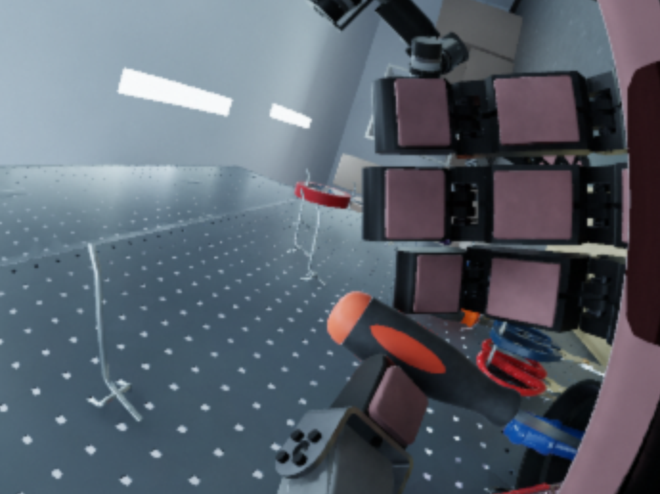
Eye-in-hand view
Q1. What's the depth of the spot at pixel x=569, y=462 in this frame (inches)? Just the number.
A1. 6.1

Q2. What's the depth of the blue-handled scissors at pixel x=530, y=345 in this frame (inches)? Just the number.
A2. 11.2

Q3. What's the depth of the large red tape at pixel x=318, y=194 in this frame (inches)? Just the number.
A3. 23.4

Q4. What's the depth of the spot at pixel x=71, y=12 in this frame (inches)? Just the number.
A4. 39.4

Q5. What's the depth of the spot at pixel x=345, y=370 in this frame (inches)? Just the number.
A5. 11.0

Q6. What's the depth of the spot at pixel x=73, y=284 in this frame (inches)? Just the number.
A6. 9.1

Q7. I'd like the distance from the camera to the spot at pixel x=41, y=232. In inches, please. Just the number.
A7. 10.5

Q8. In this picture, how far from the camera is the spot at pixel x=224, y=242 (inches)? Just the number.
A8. 17.8

